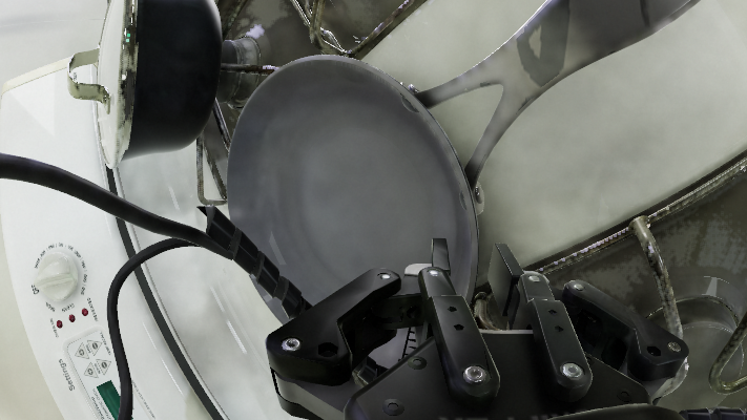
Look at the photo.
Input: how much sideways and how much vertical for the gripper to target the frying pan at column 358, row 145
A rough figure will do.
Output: 7cm to the left / 5cm up.
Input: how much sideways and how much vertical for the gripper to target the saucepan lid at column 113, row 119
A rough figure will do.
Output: 24cm to the left / 9cm up.
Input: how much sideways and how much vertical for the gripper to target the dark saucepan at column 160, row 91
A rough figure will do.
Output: 21cm to the left / 10cm up.
